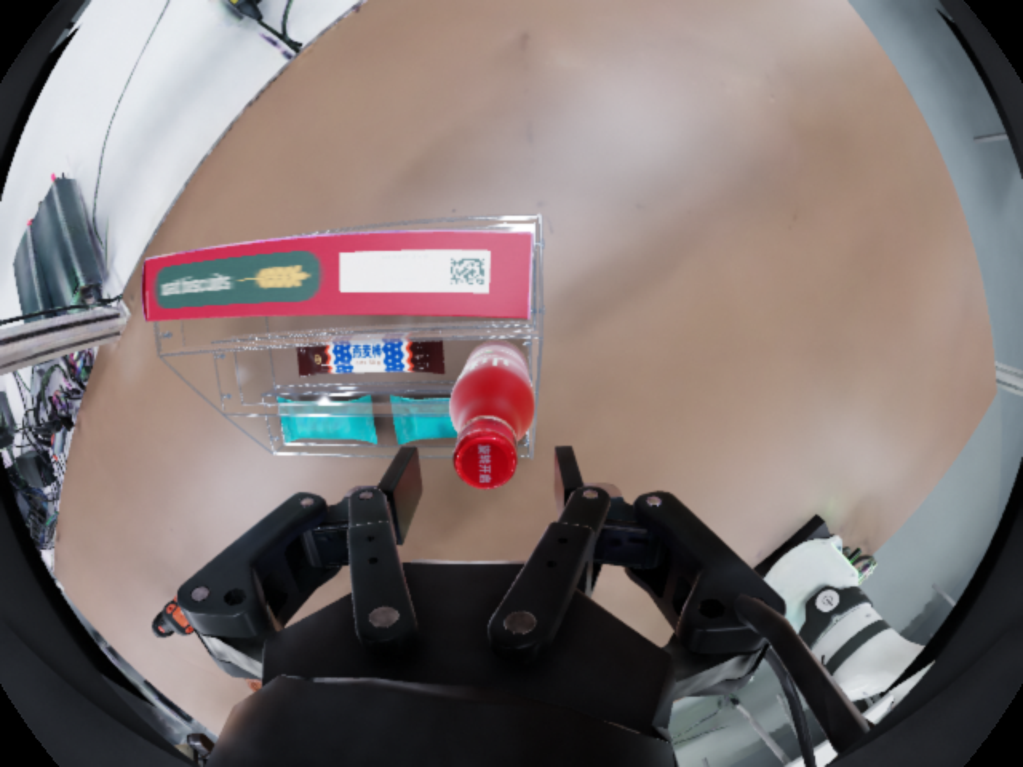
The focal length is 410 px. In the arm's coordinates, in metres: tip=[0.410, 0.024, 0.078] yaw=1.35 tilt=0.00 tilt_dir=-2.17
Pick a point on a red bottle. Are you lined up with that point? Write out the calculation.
Red bottle: at (501, 369)
Going straight down, the gripper lands at: (487, 463)
Error right in the picture ≈ 0.004 m
Error up in the picture ≈ 0.024 m
Picture right, in the arm's axes = (cos(yaw), sin(yaw)) = (cos(1.35), sin(1.35)) = (0.219, 0.976)
Picture up, in the arm's axes = (-sin(yaw), cos(yaw)) = (-0.976, 0.219)
Move = error right · picture right + error up · picture up = 0.004 · (0.219, 0.976) + 0.024 · (-0.976, 0.219) = (-0.023, 0.009) m
Goal = tip + move = (0.410, 0.024) + (-0.023, 0.009) = (0.387, 0.033) m
Length of the move = √((-0.023)² + 0.009²) = 0.025 m
Lined up (within 0.02 m)? 0.025 ≥ 0.02, so no
